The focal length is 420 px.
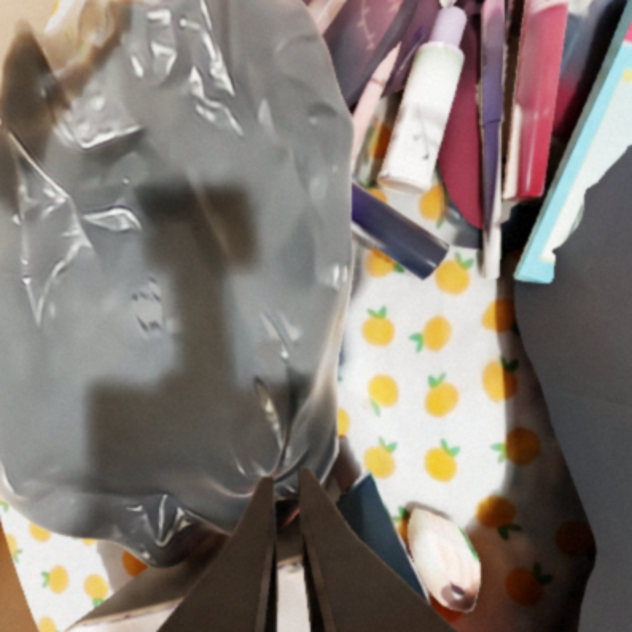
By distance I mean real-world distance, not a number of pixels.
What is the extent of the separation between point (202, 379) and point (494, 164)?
16.8cm

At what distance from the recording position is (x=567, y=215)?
7.90 inches

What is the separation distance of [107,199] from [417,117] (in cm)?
14.9

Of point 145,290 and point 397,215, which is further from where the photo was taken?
point 397,215

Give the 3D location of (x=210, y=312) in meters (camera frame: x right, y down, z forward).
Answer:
(-0.043, 0.000, 0.165)

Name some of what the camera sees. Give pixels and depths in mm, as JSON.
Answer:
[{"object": "grey plastic bag", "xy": [104, 312], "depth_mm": 192}, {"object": "dark purple cosmetic tube", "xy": [425, 255], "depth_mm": 214}, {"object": "small bottle", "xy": [438, 81], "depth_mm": 212}]

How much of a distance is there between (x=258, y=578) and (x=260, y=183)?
15.2 centimetres

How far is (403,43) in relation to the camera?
8.90 inches

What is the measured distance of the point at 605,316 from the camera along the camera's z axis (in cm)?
18.7

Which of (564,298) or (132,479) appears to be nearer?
(132,479)

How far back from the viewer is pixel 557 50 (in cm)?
19.7

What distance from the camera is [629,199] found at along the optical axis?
0.649 ft

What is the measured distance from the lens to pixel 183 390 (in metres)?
0.157

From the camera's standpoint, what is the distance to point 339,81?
0.748 ft

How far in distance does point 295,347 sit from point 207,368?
0.122ft

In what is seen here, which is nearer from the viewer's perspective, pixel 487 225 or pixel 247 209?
pixel 247 209

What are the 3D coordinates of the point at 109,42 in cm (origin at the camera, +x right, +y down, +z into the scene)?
(-9.2, -11.7, 18.8)

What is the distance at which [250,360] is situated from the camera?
146 mm
